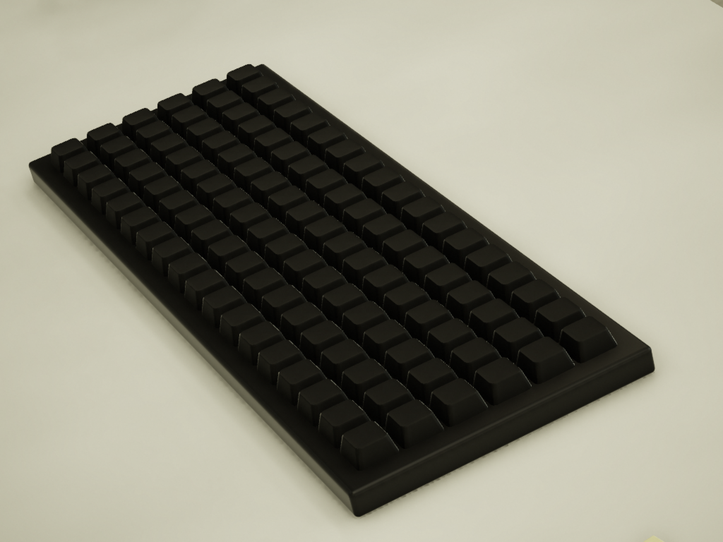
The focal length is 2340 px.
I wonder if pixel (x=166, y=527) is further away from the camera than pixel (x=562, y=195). Nope.
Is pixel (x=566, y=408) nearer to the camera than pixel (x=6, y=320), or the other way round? Pixel (x=566, y=408).
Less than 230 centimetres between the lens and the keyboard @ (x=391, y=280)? Yep.
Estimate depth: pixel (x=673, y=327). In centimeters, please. 90.3 centimetres.
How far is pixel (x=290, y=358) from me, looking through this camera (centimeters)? 91.0 centimetres.
